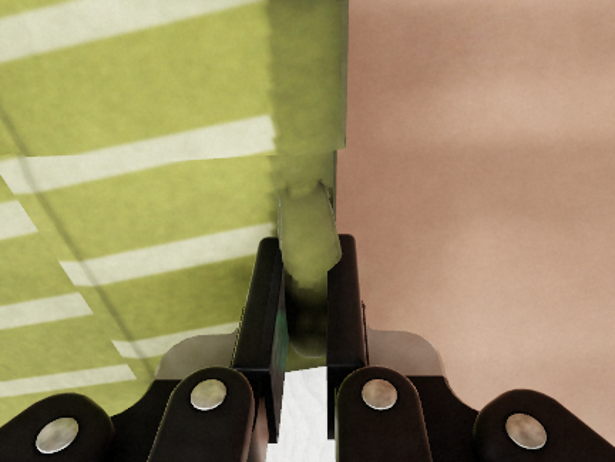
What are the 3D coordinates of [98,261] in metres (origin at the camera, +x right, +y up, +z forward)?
(-0.047, -0.007, 0.107)

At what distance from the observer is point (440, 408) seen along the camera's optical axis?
0.220 feet

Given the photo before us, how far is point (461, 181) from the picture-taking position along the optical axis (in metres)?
0.210

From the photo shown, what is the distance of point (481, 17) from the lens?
17.0cm

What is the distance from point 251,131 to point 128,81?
0.024 m

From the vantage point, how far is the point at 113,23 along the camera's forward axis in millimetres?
79

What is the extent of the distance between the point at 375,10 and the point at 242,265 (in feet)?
0.394

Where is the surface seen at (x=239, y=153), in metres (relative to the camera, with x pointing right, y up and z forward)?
(-0.013, 0.016, 0.092)

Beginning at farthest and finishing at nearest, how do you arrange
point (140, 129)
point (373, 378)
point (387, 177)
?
point (387, 177)
point (140, 129)
point (373, 378)

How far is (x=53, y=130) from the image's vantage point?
9.1cm

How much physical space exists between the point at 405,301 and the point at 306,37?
0.654ft

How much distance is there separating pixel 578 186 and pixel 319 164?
16.7 centimetres

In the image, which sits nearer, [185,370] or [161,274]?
[185,370]

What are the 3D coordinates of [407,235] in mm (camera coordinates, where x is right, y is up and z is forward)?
(51, -2, 230)

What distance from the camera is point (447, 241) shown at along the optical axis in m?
0.230

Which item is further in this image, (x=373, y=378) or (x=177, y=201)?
(x=177, y=201)

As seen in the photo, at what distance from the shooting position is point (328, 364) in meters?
0.072

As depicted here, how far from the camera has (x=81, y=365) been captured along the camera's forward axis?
0.433 ft

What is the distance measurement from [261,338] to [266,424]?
1.6cm

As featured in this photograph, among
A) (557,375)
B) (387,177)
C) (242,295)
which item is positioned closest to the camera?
(242,295)

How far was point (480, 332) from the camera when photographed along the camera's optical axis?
0.265m

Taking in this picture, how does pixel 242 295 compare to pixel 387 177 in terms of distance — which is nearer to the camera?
pixel 242 295
